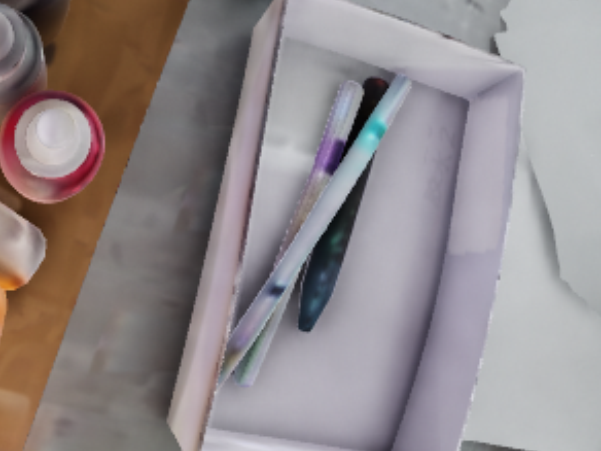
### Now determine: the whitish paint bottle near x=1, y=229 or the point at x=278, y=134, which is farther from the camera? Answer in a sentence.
Of the whitish paint bottle near x=1, y=229 and the point at x=278, y=134, the camera is farther from the point at x=278, y=134.

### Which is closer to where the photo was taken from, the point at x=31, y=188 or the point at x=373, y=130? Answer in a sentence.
In this photo, of the point at x=31, y=188 and the point at x=373, y=130, the one closer to the camera is the point at x=31, y=188.

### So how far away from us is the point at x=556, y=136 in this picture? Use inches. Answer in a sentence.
Along the camera's viewing axis, the point at x=556, y=136 is 12.6 inches out.

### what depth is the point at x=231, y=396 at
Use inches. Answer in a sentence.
Measured from the camera, the point at x=231, y=396 is 10.5 inches away.

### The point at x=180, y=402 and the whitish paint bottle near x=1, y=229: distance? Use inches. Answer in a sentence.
The straight-line distance between the point at x=180, y=402 and the whitish paint bottle near x=1, y=229 is 3.6 inches.

